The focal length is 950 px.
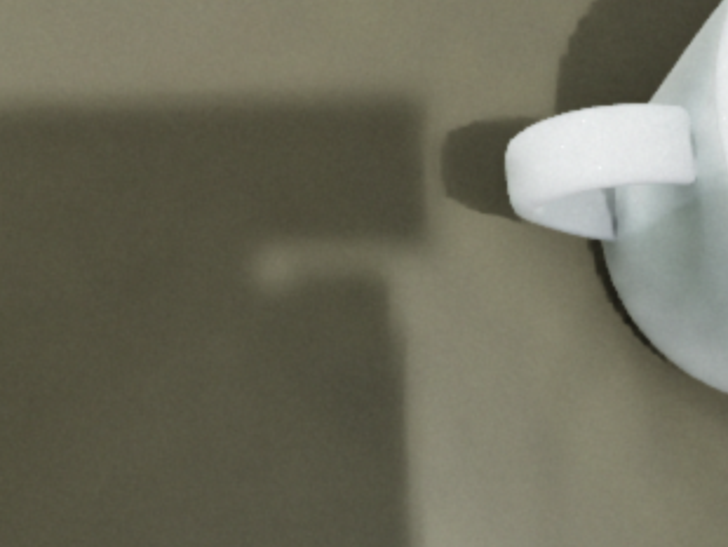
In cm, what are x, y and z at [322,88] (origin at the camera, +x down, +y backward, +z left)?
(-4.3, -22.5, 1.0)

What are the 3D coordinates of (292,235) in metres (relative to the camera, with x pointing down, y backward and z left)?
(-0.008, -0.216, 0.017)

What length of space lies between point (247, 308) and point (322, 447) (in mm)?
35

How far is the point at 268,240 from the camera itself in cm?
21.5

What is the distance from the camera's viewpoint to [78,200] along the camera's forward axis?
21.1 centimetres

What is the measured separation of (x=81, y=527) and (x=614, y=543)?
0.375 ft

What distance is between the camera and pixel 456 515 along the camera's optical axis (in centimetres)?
20.6

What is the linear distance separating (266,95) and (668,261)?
97 mm

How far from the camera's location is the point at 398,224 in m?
0.219

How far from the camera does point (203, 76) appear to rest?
222mm

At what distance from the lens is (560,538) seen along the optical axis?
20.8cm

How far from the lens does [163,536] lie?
197mm

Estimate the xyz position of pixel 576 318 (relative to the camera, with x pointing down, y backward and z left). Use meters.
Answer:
(0.010, -0.220, -0.047)

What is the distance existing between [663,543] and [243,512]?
9.1 cm

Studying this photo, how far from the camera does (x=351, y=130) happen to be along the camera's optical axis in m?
0.223

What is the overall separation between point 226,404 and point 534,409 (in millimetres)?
68

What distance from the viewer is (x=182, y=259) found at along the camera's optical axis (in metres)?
0.211
